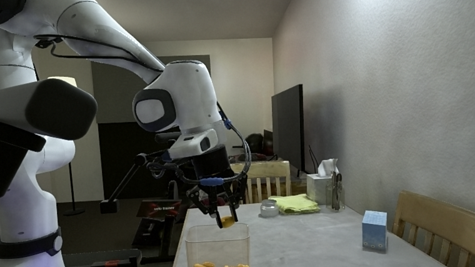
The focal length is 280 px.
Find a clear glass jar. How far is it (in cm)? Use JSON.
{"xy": [336, 194], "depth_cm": 119.8}
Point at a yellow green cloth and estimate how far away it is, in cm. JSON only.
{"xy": [303, 204], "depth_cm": 126.1}
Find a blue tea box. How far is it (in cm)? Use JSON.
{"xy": [375, 236], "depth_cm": 86.5}
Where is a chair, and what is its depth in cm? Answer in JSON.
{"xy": [457, 227], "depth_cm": 78.7}
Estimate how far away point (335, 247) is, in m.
0.89
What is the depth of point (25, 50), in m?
0.65
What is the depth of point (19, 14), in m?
0.57
